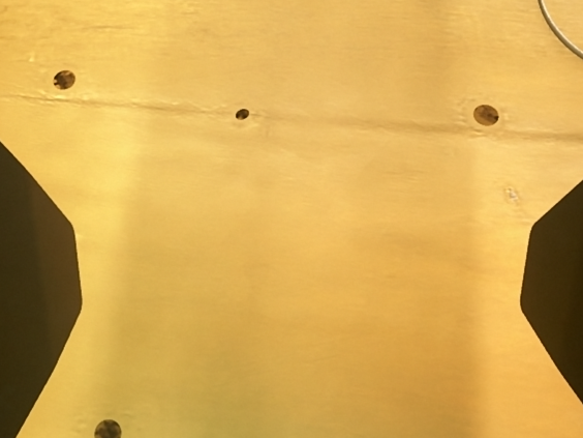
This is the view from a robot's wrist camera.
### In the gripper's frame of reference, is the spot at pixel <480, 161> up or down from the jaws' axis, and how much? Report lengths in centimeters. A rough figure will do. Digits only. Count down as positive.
4

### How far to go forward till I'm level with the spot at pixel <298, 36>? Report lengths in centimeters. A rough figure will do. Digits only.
20

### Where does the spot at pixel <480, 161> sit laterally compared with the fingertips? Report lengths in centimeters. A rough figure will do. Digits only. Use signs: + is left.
-7

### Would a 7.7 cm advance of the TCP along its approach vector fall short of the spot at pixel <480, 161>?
Yep.

